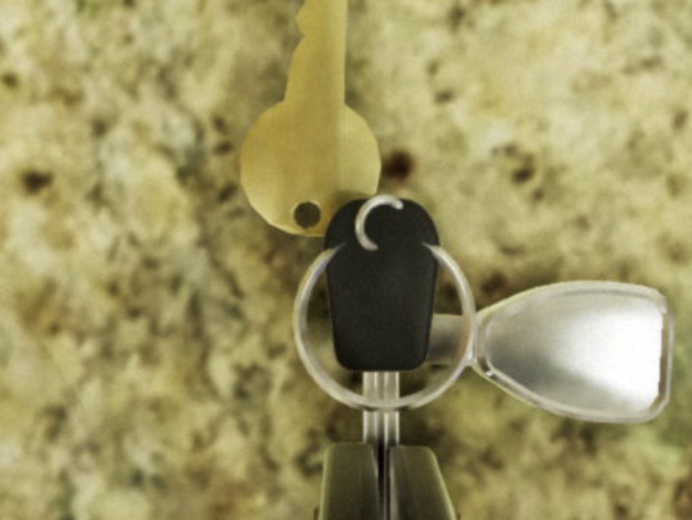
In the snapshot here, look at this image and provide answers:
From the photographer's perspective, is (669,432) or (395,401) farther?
(669,432)

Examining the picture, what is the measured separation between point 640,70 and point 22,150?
116 millimetres

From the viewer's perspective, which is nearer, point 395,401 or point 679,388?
point 395,401

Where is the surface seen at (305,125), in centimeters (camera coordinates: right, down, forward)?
(-0.6, -2.2, 10.1)

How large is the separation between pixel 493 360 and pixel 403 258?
0.021 meters

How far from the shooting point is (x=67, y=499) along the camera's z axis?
0.387ft

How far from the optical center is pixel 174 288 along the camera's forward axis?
11.7 centimetres

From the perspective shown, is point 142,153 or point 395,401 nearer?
point 395,401

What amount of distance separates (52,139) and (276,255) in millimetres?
47

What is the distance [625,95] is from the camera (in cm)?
11.5

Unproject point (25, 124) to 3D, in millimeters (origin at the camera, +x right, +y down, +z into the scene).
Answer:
(-59, -25, 117)

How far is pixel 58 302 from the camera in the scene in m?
0.117

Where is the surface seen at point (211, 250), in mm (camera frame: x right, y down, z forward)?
(-25, -2, 117)

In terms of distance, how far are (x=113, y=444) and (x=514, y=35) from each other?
10.5cm

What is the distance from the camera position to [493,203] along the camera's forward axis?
0.379 feet

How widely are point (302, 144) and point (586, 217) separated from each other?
0.055m

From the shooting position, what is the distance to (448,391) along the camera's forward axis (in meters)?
0.116

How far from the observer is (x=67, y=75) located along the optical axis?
117mm

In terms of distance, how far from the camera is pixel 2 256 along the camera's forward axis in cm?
11.8

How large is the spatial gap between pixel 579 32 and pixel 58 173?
3.94 inches

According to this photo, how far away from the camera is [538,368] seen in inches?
3.85
